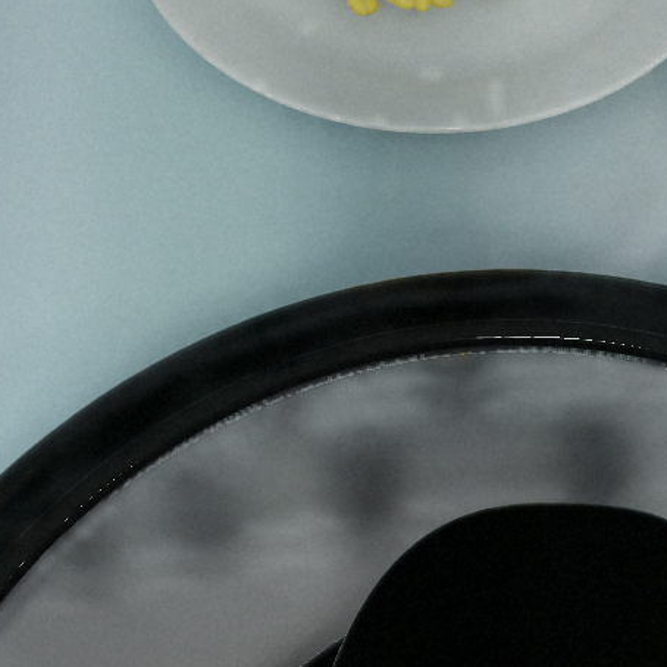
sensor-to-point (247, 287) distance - 0.24 m
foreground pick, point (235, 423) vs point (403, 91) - Point (235, 423)
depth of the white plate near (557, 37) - 0.25 m
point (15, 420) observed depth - 0.23 m
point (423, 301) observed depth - 0.19 m
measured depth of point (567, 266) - 0.23 m
